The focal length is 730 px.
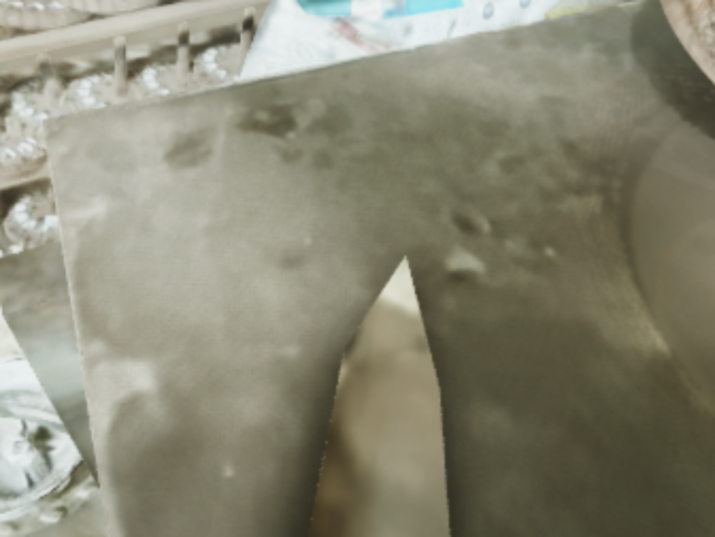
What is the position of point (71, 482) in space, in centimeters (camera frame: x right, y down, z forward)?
(-25.3, 18.9, 66.8)

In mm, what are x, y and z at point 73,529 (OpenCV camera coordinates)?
(-265, 244, 706)

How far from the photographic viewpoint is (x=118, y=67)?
3.121 ft

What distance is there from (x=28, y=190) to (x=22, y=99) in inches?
8.59

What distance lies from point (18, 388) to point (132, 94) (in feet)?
1.38

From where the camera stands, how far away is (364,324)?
205mm

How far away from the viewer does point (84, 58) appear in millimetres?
1114

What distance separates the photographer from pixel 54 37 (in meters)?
0.82

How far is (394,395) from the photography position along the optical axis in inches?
7.44

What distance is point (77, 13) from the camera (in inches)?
33.11

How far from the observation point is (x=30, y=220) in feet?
3.50

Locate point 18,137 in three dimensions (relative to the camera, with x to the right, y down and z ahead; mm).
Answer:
(-427, -166, 943)

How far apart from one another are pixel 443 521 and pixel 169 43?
43.56 inches

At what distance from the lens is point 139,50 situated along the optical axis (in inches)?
44.58

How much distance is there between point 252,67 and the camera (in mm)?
822
